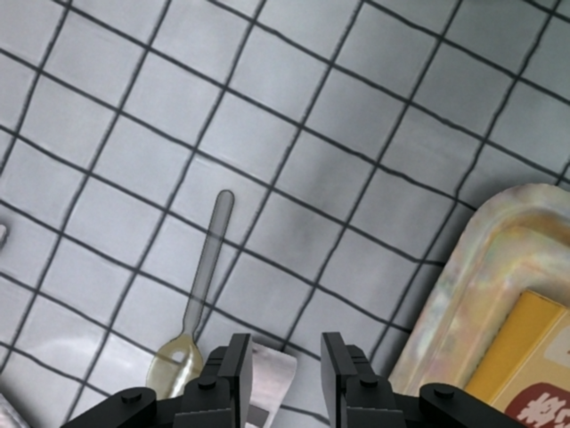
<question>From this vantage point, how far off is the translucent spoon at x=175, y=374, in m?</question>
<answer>0.232 metres.</answer>
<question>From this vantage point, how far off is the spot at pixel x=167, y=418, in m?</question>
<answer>0.103 metres.</answer>
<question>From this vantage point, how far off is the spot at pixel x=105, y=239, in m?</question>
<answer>0.228 metres.</answer>
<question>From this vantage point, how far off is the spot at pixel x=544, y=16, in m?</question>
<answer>0.219 metres.</answer>
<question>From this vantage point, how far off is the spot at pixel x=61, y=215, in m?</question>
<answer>0.227 metres.</answer>
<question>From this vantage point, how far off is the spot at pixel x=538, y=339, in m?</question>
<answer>0.204 metres.</answer>
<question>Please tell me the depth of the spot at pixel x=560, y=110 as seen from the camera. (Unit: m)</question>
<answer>0.223 metres.</answer>
